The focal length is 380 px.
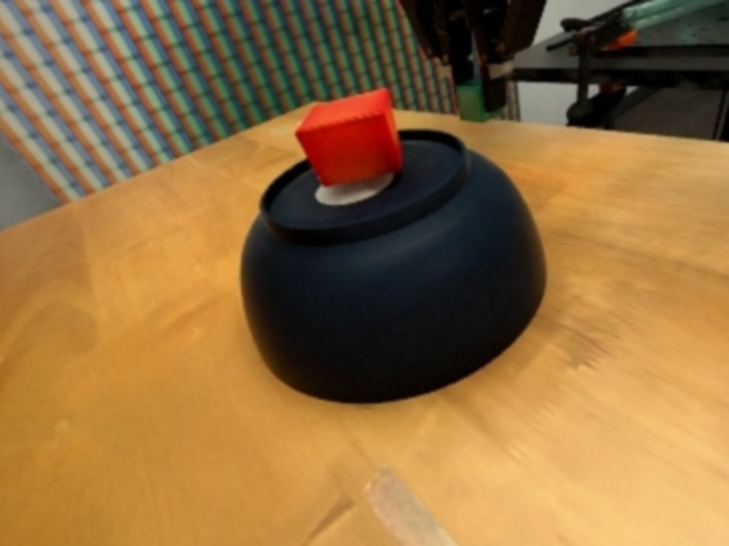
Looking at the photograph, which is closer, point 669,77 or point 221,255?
point 221,255

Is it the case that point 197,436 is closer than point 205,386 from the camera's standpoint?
Yes

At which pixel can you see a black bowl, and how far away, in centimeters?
(316, 298), 15.1 centimeters

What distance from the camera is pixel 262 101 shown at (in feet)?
2.746

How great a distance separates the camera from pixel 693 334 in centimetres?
13.4

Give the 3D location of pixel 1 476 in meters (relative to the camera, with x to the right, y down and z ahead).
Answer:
(-0.158, 0.090, 0.201)

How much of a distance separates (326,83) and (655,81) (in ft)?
2.274

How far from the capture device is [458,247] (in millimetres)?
143

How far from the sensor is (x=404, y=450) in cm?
14.2

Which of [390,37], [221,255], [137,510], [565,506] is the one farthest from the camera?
[390,37]

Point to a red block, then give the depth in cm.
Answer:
(328,143), 16.0 cm

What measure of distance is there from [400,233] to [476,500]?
0.311 ft

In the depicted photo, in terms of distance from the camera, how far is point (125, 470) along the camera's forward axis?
18.0cm

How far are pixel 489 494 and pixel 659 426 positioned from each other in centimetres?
6.2

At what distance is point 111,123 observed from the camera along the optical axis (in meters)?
0.740

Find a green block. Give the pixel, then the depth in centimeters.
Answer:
[476,111], 29.6 centimeters

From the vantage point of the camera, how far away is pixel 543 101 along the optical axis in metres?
1.536

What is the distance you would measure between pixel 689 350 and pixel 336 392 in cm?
14.1

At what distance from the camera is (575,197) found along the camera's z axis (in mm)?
226

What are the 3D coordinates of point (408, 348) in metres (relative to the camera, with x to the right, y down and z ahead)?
(0.020, 0.028, 0.146)
